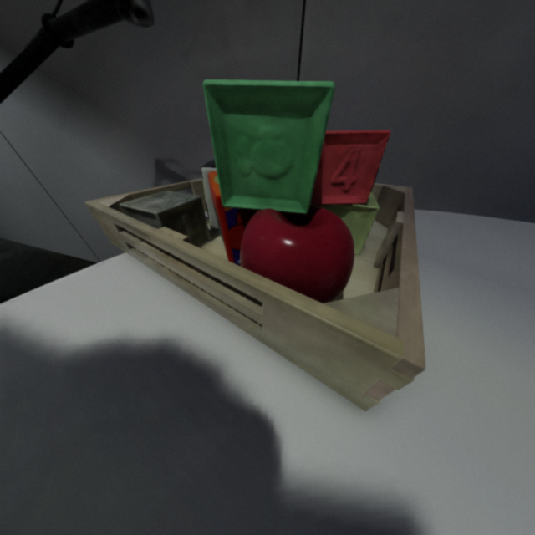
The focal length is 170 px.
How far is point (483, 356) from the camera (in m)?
0.10
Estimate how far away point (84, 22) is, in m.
0.29
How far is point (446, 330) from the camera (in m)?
0.12
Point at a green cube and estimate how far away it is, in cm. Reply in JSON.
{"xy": [262, 153], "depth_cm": 8.3}
